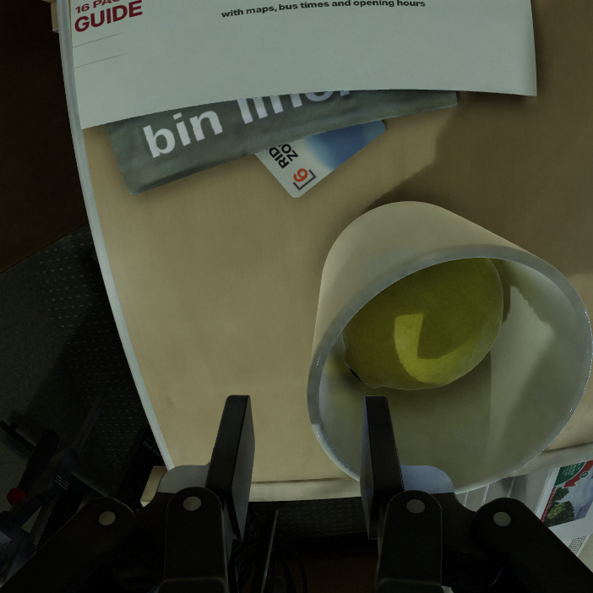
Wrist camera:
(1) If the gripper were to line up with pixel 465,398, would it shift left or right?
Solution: Right
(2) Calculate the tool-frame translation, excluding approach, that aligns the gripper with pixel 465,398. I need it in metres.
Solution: Right 0.067 metres, down 0.024 metres
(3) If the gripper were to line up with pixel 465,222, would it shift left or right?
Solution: Right
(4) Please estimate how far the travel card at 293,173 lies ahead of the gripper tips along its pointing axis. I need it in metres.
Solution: Approx. 0.098 metres
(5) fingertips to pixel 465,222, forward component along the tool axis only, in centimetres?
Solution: Approx. 3.6 centimetres
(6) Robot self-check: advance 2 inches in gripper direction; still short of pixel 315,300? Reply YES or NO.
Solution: YES
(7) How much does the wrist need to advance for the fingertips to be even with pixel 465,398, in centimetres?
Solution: Approx. 4.2 centimetres
